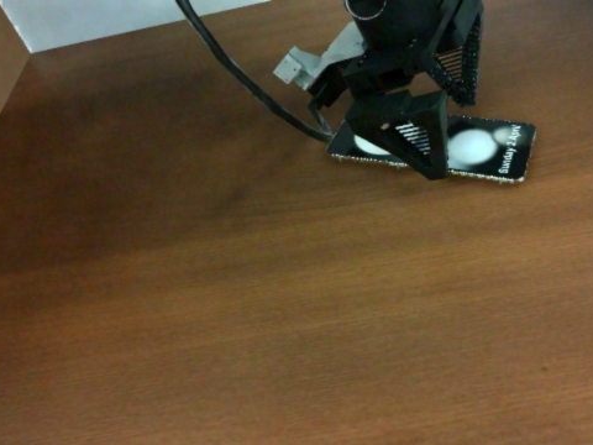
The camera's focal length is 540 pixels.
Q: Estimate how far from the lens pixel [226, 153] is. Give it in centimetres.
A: 51.0cm
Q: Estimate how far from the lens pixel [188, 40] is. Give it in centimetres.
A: 69.2cm
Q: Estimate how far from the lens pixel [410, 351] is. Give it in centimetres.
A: 33.3cm
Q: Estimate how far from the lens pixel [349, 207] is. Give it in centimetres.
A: 43.0cm
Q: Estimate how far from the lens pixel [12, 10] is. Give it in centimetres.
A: 71.8cm
